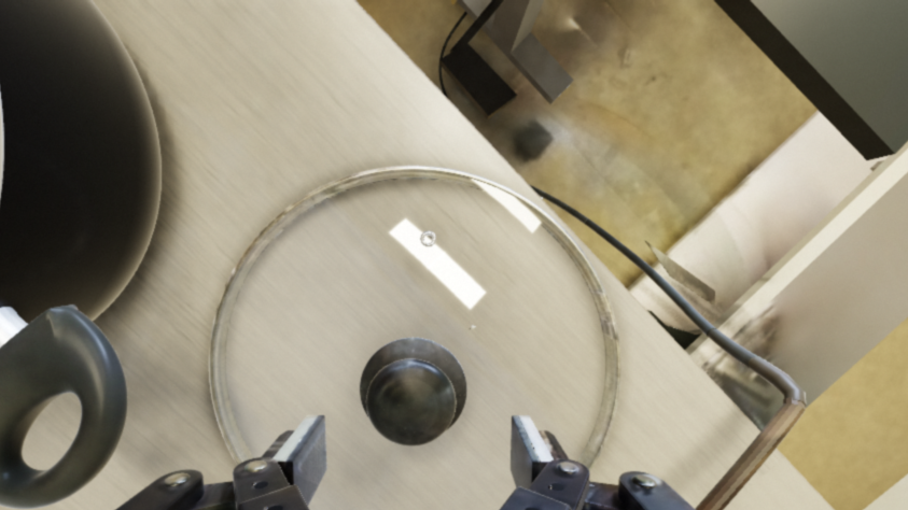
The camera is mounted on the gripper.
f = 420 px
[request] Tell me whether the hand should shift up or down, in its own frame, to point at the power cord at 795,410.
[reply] down
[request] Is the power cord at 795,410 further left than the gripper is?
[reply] no
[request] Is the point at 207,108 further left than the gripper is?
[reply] yes
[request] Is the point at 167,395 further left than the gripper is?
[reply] yes
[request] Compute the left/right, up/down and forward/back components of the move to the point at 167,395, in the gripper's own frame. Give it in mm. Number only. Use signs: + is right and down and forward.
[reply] [-164, 19, 97]
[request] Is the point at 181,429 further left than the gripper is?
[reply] yes
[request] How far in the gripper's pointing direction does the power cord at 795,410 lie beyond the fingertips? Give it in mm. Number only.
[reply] 60
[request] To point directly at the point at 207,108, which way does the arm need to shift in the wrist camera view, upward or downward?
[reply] up
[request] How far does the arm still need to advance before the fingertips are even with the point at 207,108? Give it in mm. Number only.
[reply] 97
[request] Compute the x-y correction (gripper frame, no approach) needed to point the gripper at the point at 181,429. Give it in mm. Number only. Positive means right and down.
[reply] [-157, 42]
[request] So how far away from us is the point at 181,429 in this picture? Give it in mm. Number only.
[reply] 272
